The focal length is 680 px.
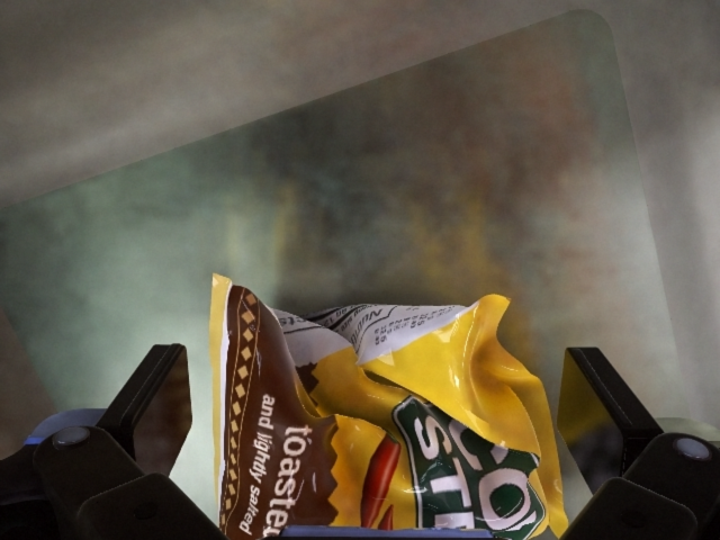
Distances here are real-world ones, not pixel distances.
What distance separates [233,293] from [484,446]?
0.083 meters

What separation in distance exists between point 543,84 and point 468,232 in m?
0.050

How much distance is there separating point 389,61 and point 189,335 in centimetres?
11.0

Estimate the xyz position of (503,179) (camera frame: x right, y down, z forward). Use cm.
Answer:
(4.5, -2.8, 21.1)

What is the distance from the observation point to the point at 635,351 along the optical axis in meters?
0.230

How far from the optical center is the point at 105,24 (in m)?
0.175

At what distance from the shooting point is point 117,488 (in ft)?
0.298

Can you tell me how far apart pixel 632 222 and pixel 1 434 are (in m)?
0.222

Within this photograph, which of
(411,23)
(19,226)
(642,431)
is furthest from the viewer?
(19,226)

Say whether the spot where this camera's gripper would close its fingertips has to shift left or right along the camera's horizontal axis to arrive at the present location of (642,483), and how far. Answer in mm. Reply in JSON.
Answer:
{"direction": "right", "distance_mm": 38}

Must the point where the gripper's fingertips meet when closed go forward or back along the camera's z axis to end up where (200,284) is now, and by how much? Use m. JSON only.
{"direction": "forward", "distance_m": 0.055}

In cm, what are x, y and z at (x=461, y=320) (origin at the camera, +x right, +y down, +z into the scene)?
(2.5, 1.3, 17.0)

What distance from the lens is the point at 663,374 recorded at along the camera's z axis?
0.233 metres

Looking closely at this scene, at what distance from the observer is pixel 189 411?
15.4 cm

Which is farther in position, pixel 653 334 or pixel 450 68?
pixel 653 334

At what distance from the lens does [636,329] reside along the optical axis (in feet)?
0.747

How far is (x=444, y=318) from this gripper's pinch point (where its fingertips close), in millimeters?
23

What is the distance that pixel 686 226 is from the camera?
0.214 m

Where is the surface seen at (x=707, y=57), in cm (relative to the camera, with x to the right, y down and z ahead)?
(9.8, -6.0, 19.3)

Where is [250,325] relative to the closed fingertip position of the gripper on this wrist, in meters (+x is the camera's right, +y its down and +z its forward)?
(-0.030, -0.008, 0.004)

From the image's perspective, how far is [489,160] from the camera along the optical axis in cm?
20.9

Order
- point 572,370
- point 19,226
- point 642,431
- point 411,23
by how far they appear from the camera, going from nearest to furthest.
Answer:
point 642,431
point 572,370
point 411,23
point 19,226

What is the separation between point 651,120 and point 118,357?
187 millimetres

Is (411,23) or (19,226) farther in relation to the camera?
(19,226)

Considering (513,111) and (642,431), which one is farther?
(513,111)

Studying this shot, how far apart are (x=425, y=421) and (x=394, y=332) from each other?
0.085 feet

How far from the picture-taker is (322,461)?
0.579 ft
